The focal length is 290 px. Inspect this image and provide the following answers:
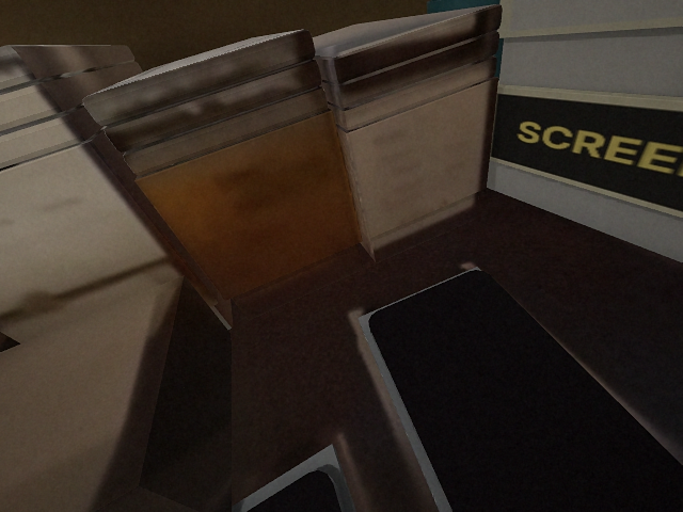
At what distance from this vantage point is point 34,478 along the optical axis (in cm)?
9.0

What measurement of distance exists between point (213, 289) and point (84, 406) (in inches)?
3.37

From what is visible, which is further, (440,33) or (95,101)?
(440,33)

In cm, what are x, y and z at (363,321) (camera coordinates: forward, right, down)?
(17.3, 1.3, 3.9)

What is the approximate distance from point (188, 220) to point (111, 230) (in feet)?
0.109

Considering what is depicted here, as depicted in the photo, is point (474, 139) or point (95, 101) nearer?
point (95, 101)

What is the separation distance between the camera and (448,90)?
15.8 cm

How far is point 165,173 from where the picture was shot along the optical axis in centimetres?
13.1

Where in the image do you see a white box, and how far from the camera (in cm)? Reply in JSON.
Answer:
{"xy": [602, 53], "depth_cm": 15.1}

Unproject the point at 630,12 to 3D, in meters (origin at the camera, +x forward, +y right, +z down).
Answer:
(0.133, 0.133, -0.112)

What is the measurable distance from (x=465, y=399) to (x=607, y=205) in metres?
0.158

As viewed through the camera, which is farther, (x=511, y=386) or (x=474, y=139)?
(x=474, y=139)

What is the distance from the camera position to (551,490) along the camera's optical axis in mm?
96

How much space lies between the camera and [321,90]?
0.447 feet

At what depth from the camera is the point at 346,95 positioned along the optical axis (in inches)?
5.55

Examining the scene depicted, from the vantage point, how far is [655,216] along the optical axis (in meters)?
0.162

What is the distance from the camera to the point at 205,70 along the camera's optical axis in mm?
117

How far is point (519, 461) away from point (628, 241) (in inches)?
6.33
